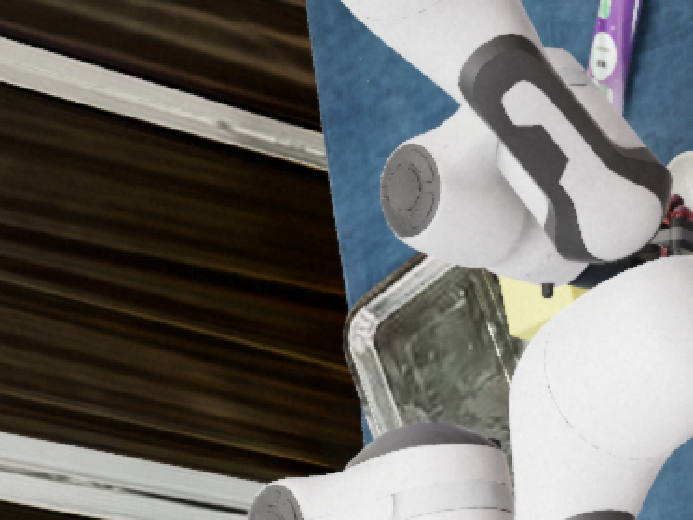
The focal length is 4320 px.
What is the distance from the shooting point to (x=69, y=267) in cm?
373.8

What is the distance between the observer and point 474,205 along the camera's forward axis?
3178 mm

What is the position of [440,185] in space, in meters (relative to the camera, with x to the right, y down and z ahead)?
(0.069, -0.055, 3.162)

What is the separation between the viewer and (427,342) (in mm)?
3666

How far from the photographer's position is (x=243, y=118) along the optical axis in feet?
13.31

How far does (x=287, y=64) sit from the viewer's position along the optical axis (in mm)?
4091

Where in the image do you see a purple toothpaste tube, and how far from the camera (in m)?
(617, 45), 3.556 m

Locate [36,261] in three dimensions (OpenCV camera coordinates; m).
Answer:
(-0.266, 0.002, 3.708)

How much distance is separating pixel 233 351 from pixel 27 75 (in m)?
0.31

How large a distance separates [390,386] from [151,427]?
206mm

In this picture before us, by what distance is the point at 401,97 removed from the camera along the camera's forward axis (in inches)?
147.27

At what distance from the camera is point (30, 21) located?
12.670 feet

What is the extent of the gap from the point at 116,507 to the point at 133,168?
0.44 m

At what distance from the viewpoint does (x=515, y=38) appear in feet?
9.84

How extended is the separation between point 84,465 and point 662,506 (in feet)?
1.58
